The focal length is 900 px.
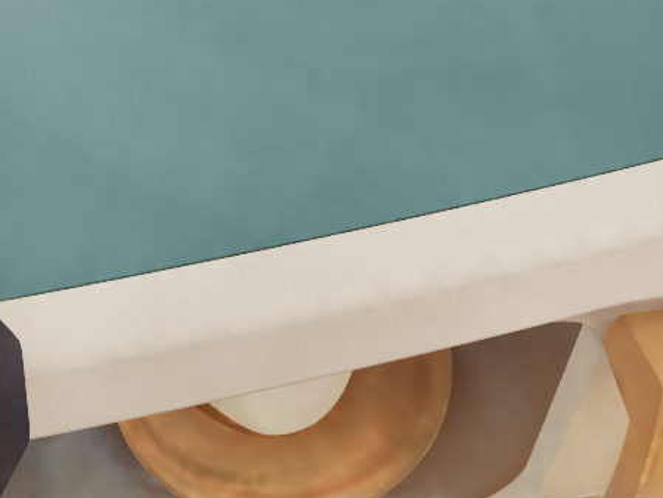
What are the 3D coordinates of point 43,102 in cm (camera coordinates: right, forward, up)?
(-4.4, 13.5, 2.2)

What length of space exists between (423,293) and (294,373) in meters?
0.02

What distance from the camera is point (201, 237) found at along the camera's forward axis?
0.12m

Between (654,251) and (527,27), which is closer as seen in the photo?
(654,251)

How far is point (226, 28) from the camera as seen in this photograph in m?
0.14

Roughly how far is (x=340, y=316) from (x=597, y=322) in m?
0.05

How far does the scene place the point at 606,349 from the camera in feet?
0.50

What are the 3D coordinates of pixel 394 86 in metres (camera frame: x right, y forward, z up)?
(0.010, 0.137, 0.025)

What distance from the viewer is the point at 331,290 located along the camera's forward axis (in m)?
0.11

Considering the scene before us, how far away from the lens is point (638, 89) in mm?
136

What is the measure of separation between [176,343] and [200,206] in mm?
21

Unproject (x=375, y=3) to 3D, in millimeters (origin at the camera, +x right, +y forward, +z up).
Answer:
(7, 149, 41)

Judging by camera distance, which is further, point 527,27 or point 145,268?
point 527,27

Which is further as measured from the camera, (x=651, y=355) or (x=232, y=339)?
(x=651, y=355)

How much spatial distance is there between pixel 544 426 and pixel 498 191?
0.281 feet

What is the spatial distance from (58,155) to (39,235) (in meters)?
0.01

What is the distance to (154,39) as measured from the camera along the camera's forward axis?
14.4 cm

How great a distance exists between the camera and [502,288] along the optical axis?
120 mm

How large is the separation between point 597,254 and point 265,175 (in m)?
0.05

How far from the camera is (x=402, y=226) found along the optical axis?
0.393 ft

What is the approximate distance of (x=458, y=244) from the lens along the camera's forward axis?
118mm
